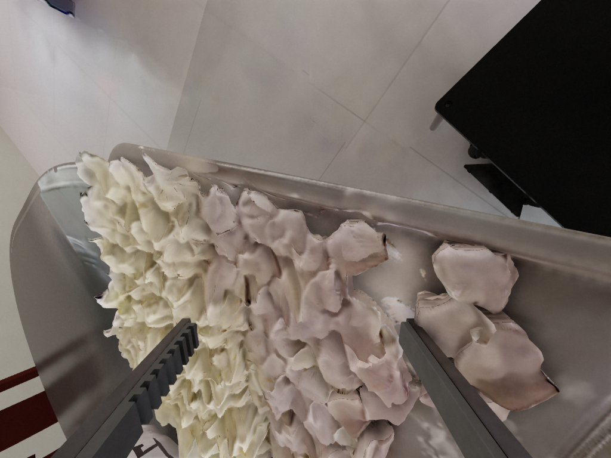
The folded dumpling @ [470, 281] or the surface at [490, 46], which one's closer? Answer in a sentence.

In the comparison between the surface at [490, 46] and the folded dumpling @ [470, 281], the closer to the camera is the folded dumpling @ [470, 281].

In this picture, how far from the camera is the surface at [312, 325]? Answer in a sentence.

The distance between the lens and the surface at [312, 325] is 10.9 cm.

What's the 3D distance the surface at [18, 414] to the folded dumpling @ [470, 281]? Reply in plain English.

Straight-line distance, the surface at [18, 414] to the folded dumpling @ [470, 281]: 160.4 cm.

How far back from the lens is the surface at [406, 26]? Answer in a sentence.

The surface at [406, 26] is at a depth of 64.7 cm.

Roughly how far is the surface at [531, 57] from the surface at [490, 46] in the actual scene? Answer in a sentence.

As the crow flies, the surface at [531, 57] to the surface at [490, 46] is 38.1 cm.

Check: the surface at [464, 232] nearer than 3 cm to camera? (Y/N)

N

